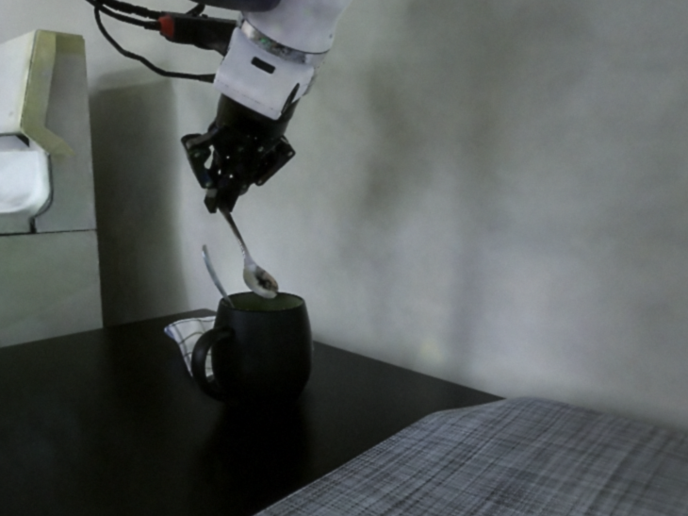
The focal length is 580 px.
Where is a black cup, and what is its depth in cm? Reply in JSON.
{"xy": [270, 374], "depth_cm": 56.3}
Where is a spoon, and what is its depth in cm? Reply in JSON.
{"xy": [263, 280], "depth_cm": 64.7}
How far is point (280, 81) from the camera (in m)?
0.502
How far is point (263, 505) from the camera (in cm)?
43.1
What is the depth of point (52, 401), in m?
0.615
